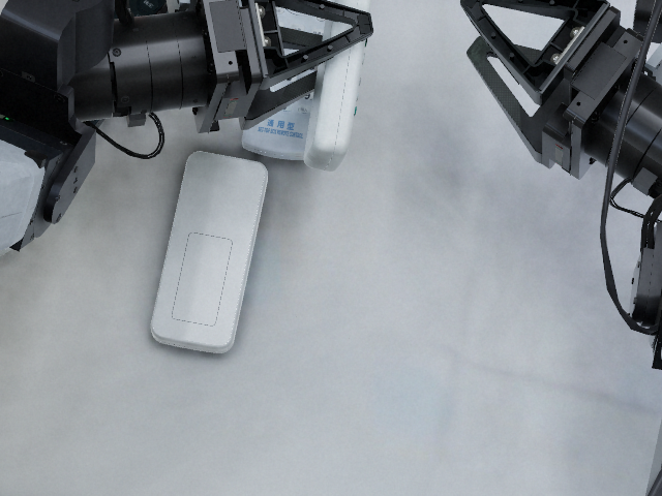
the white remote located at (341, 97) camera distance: 1.24 metres
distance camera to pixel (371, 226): 1.41 metres
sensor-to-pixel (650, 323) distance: 1.17 metres
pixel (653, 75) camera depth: 1.22 metres
